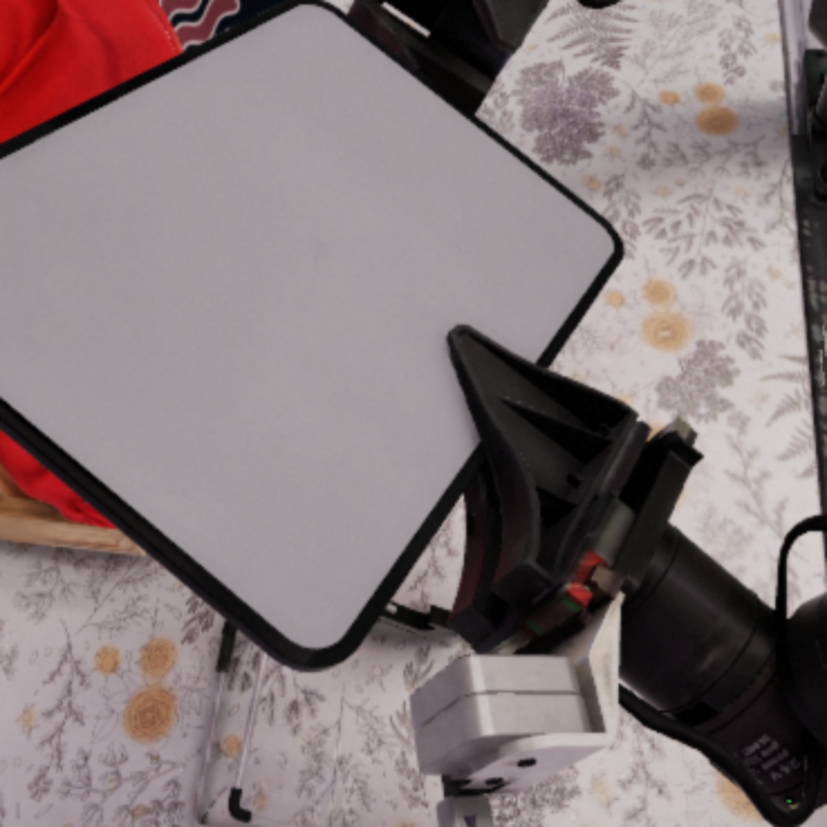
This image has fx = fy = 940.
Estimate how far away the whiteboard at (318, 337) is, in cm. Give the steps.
Physical size ≈ 21.3 cm
Edges: (56, 116), (477, 470)
Size in pixels = sqrt((477 - 56)^2 + (470 - 116)^2) = 550 px
Depth = focal length * physical size / size in pixels = 940 * 21.3 / 550 = 36.4 cm
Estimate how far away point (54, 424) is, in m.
0.29
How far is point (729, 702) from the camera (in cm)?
32.5
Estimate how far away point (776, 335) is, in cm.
77.7
